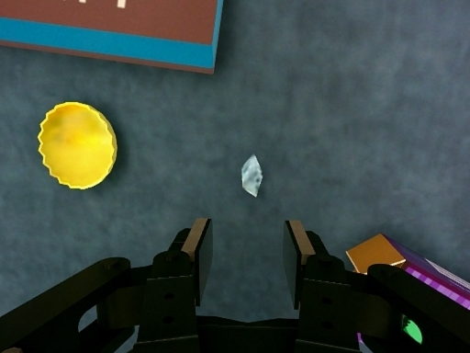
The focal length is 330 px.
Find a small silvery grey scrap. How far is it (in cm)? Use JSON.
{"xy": [253, 176], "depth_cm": 21.0}
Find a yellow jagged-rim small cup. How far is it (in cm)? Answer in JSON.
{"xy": [80, 130], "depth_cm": 21.0}
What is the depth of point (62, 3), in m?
0.15
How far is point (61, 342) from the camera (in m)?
0.08
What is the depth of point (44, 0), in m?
0.15
